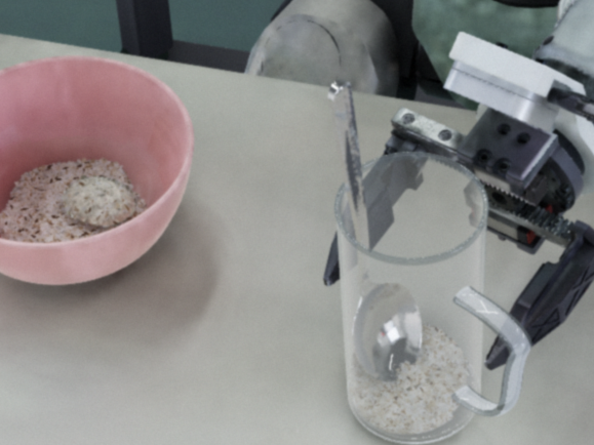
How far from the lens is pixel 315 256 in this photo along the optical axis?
107.4cm

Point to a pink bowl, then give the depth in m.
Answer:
[148, 143], 1.101 m

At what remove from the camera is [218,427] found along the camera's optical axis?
1.002 meters

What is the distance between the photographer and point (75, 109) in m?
1.112

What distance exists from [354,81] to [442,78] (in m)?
0.053

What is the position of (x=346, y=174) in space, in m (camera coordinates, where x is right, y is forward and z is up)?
(0.021, 0.917, 0.020)

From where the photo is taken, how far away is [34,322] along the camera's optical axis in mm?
1052

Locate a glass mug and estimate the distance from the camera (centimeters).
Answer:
[435,344], 93.8 centimeters

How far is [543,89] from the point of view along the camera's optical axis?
3.030 feet

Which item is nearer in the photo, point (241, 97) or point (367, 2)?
point (241, 97)

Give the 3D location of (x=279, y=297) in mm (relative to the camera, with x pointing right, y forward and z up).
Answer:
(-8, 1056, -37)

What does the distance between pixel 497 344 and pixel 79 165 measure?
27.0 cm

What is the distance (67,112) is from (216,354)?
16.4 cm

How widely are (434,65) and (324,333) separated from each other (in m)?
0.311

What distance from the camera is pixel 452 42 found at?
1.277m

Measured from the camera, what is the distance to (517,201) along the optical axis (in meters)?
0.991

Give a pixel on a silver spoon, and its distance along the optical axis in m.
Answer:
(345, 116), 0.896 m

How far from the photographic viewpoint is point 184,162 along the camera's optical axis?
104.1 centimetres
